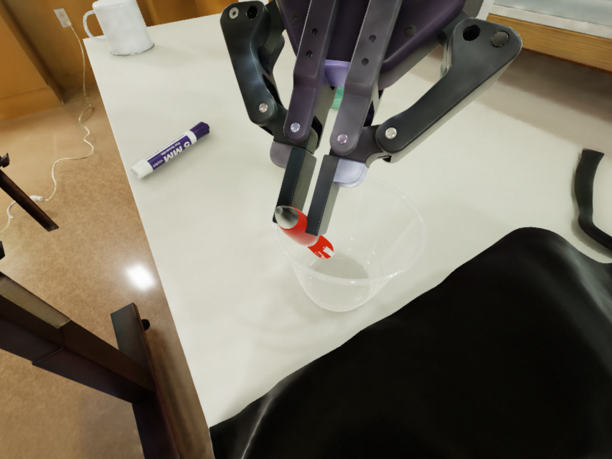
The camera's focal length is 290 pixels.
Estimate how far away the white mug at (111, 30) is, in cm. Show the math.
Real size ≈ 12.5 cm
Edge pixels: (91, 39), (142, 17)
Size in the image = √((142 − 91)² + (39 − 17)²) = 56 px
Distance from the camera = focal length × real size ÷ size in the image = 290 × 12.5 ÷ 56 = 64.7 cm
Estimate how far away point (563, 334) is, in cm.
14.1
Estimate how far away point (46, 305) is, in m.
0.342
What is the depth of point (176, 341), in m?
0.987
